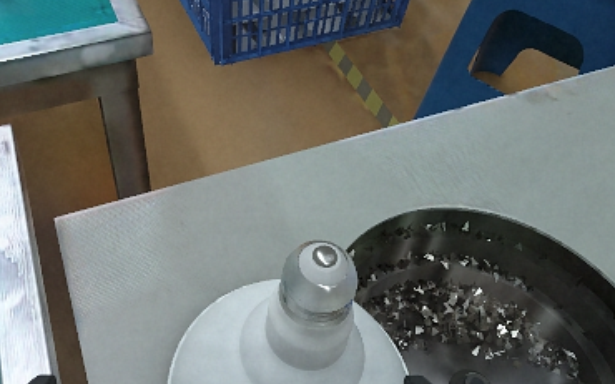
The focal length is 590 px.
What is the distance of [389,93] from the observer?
1.542 meters

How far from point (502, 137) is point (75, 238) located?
0.974 feet

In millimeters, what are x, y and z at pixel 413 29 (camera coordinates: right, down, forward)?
(304, -475, 1737)

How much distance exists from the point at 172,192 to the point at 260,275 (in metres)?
0.080

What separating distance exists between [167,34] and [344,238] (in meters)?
1.400

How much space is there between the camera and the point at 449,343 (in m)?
0.412

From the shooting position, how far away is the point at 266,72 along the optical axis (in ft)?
5.080

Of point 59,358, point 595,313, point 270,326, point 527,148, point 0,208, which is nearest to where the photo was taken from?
point 270,326

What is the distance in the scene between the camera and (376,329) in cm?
28.8

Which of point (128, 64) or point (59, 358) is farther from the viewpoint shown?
point (59, 358)

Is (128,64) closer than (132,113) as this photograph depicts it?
Yes

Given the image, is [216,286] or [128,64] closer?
[216,286]

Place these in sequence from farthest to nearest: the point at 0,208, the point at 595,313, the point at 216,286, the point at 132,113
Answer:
1. the point at 132,113
2. the point at 595,313
3. the point at 216,286
4. the point at 0,208

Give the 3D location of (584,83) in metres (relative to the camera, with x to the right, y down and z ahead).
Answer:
(0.212, -0.085, 0.484)

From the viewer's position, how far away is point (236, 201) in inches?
14.55

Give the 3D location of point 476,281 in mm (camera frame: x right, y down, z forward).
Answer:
(116, 62, 441)

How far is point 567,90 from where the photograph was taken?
47.7cm

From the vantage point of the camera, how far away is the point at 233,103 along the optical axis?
145.8 centimetres

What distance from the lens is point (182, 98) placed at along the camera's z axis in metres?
1.450

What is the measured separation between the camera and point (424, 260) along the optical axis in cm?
42.4

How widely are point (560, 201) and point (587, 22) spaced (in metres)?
0.785

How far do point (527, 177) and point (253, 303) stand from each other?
0.749 ft
